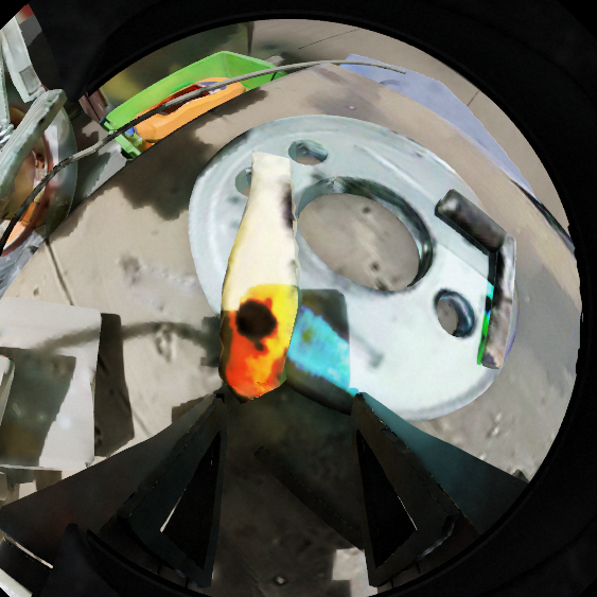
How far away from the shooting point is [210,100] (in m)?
0.461

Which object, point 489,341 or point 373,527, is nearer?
point 373,527

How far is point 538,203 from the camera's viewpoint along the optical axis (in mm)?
168

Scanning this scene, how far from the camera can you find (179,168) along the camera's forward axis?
0.524 ft

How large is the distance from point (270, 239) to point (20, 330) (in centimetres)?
11.9

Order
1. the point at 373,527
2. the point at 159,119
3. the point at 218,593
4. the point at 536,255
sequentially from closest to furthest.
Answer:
the point at 373,527 < the point at 218,593 < the point at 536,255 < the point at 159,119

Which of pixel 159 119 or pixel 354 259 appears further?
pixel 159 119

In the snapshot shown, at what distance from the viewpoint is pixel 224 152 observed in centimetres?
14.4

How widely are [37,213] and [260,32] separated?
3.142 ft

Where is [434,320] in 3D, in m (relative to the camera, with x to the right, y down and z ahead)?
(0.062, 0.010, 0.117)

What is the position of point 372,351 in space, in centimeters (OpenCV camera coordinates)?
(3.1, 2.2, 11.2)

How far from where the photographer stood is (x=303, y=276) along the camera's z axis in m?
0.121

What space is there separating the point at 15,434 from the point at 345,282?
151 millimetres

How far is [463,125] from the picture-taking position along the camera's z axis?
1.304 ft

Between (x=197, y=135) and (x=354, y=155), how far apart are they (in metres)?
0.114

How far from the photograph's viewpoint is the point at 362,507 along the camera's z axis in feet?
0.230

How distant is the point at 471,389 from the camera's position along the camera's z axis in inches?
4.25
